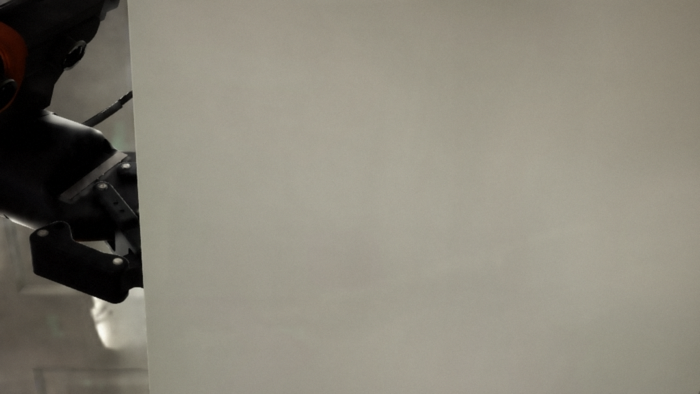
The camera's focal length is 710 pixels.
Taking depth into account, what's the distance between point [373, 41] and point [552, 214]?
(1) 62 mm
(2) 203 mm
(3) 112 mm
Answer: (3)
distance from camera to point [558, 194]?
(1) 301 mm
(2) 197 mm
Answer: (1)
Estimate the camera's range to point [644, 94].
(1) 273 mm
(2) 492 mm
(3) 887 mm
Answer: (1)
depth of point [373, 41]
(1) 487 mm
(2) 260 mm
Answer: (2)
How far apart are point [558, 194] and point [362, 294] in real space, point to point?
(1) 63 mm
(2) 253 mm
(3) 100 mm
(4) 159 mm
Answer: (3)
From where this photo was taken, how far away is point [614, 30]?
(1) 82 mm
(2) 145 mm
(3) 258 mm
(4) 46 mm
Answer: (3)
How far apart are point [644, 94] and point [448, 119] in real space, point to point?
(1) 107 mm
(2) 75 mm
Answer: (2)
